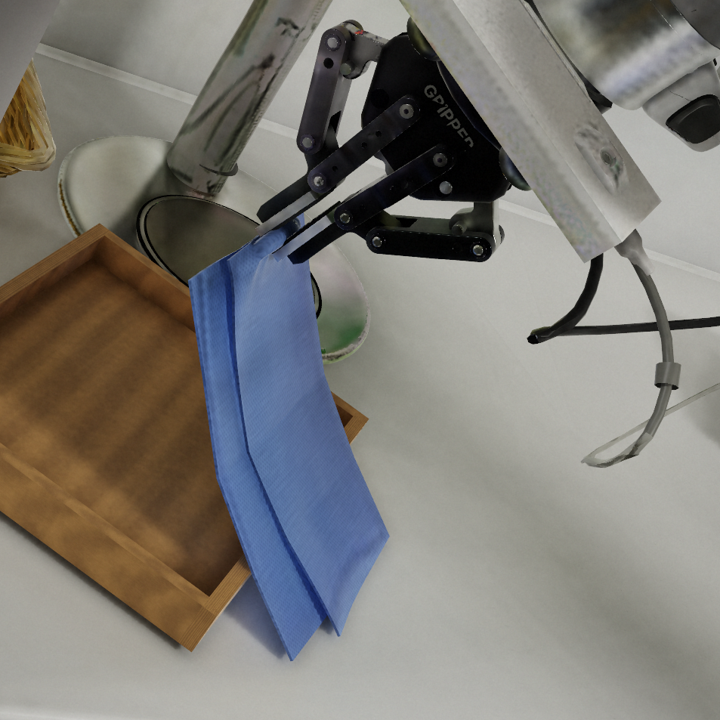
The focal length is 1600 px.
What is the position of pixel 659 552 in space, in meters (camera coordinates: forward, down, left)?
(1.022, 0.123, -0.191)

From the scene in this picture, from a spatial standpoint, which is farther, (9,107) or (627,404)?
(627,404)

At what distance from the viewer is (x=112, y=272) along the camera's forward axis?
91.1 cm

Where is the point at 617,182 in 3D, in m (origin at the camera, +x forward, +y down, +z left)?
(0.606, -0.067, -0.097)

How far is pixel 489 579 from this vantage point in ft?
2.952

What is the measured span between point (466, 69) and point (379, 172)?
64.9cm

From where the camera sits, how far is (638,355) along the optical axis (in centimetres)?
123.7

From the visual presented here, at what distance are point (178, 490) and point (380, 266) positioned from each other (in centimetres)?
37.1

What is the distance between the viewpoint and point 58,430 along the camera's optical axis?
77.9cm

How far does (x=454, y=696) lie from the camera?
31.68 inches

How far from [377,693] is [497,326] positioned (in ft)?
1.396

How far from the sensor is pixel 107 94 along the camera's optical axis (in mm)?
1107

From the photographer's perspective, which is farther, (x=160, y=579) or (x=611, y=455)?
(x=611, y=455)

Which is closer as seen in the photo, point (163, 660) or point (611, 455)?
point (163, 660)

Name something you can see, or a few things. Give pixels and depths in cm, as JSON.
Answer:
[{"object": "wooden tray wall", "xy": [76, 539], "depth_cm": 71.9}, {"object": "blue folded cloth", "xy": [258, 434], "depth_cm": 76.9}]

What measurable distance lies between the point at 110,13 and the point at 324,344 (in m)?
0.296

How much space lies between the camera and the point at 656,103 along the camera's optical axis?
66.6 centimetres

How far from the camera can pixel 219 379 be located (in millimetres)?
732
